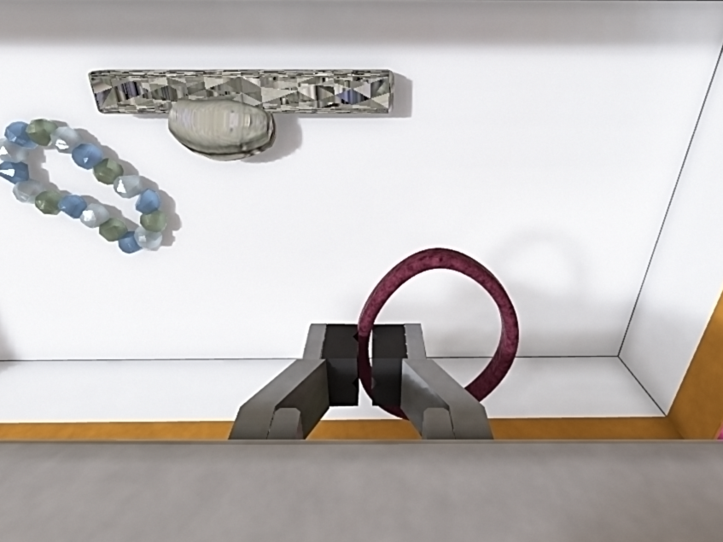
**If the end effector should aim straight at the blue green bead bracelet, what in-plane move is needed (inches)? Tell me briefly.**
Shift it 4 in left and 2 in up.

